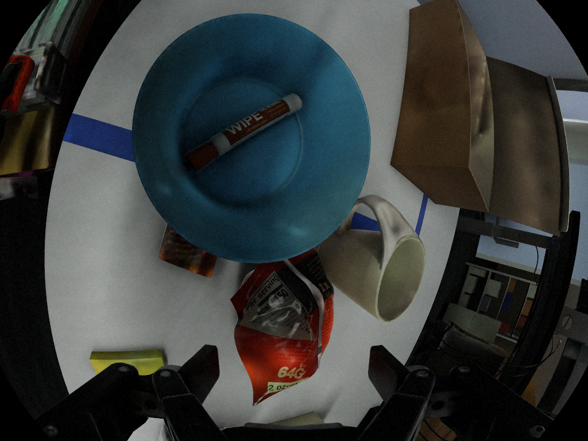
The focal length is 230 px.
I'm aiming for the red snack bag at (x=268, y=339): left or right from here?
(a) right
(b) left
b
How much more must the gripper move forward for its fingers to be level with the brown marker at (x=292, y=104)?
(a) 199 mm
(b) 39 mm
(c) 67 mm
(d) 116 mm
b
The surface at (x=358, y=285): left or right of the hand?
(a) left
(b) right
b
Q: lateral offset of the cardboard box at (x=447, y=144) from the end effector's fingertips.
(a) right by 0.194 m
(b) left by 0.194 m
a
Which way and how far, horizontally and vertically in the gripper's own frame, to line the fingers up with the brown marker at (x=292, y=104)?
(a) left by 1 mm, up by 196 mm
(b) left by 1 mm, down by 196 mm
a
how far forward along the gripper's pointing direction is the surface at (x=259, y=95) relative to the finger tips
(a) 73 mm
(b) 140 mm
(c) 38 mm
c
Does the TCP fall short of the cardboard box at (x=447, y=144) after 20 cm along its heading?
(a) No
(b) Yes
a
